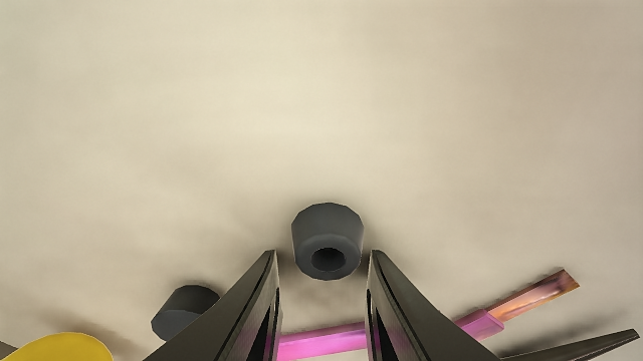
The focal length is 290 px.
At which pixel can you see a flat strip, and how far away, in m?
(562, 281), 0.099 m

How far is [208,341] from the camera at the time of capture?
5.2cm

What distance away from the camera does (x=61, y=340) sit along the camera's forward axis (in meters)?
0.108

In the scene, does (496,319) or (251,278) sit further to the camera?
(496,319)

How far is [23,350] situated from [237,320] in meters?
0.099

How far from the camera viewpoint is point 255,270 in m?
0.081

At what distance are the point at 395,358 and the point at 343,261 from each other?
30 mm

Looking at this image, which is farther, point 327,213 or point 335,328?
point 335,328

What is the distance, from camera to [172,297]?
99 mm

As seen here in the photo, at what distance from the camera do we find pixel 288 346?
118mm

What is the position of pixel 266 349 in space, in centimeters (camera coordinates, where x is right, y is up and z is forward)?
(-1.6, -4.9, 8.4)

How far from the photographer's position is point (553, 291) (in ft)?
0.336

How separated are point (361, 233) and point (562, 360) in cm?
10.4

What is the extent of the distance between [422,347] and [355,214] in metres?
0.040

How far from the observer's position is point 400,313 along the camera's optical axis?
61mm

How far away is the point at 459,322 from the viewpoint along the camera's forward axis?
11.2cm

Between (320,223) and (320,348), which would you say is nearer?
(320,223)

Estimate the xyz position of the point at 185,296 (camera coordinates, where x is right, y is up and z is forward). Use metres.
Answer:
(-0.046, -0.039, 0.097)
